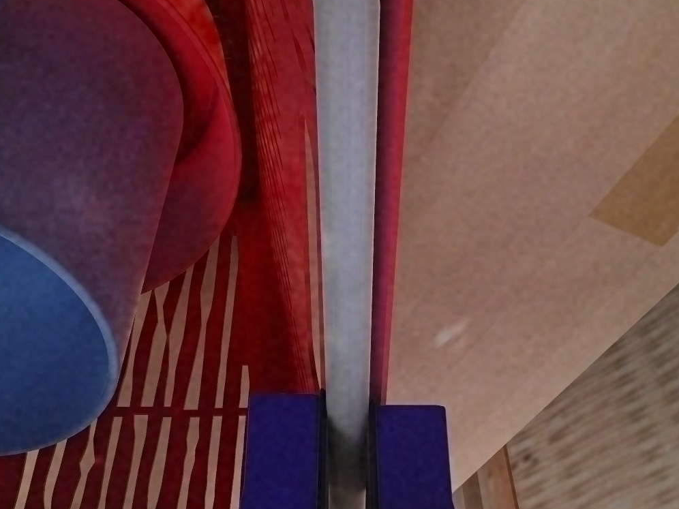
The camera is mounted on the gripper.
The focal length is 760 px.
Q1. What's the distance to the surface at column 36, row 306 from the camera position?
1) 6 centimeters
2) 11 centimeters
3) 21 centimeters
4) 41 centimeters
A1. 3)

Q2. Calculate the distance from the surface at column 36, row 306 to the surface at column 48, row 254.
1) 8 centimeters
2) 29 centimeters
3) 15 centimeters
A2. 1)

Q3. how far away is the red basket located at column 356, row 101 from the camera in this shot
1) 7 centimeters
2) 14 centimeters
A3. 1)

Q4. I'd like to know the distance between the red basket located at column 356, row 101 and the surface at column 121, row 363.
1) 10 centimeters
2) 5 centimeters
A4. 1)

